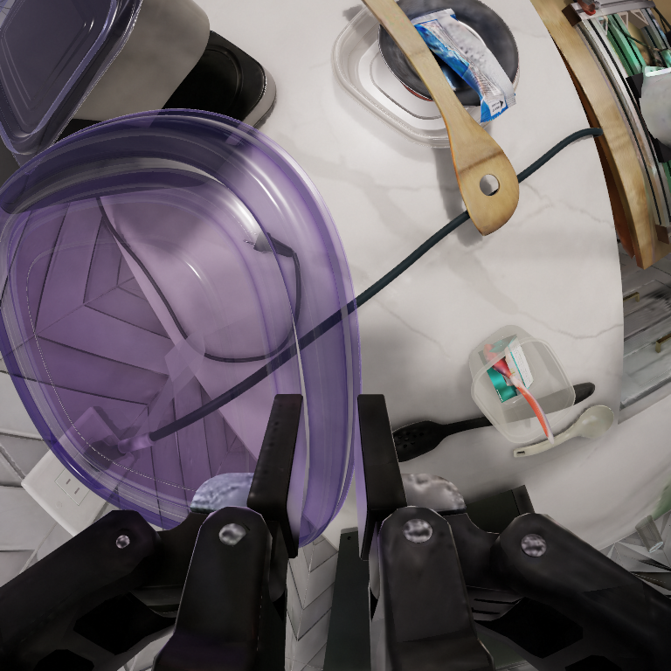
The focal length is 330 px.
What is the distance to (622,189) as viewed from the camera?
432 mm

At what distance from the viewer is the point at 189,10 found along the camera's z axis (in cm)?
10.9

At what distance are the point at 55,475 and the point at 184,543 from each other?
30.0 centimetres

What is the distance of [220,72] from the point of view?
0.25 metres

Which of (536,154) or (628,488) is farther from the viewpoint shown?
(628,488)

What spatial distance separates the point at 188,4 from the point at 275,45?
20.9 cm

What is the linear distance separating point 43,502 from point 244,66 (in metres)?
0.46

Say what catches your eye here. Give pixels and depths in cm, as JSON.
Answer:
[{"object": "light wooden spoon", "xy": [470, 149], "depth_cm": 24.1}, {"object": "power cord", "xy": [425, 246], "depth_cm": 28.3}, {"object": "red utensil", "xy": [499, 365], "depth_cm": 38.1}, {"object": "white utensil", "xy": [590, 425], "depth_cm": 43.4}, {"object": "black slotted spoon", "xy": [422, 444], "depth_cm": 47.3}]

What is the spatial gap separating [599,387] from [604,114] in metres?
0.51

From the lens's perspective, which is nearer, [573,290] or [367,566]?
[573,290]

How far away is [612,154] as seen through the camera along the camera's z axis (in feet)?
1.32

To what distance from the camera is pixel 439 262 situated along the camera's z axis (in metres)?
0.36

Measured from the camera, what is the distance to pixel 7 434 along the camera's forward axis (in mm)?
180

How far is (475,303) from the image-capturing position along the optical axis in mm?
376

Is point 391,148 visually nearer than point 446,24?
No

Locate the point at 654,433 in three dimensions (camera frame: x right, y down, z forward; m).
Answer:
(0.669, 0.206, 0.437)

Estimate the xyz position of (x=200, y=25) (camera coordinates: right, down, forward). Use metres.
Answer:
(-0.082, -0.188, 0.125)

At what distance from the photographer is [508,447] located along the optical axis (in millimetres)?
472
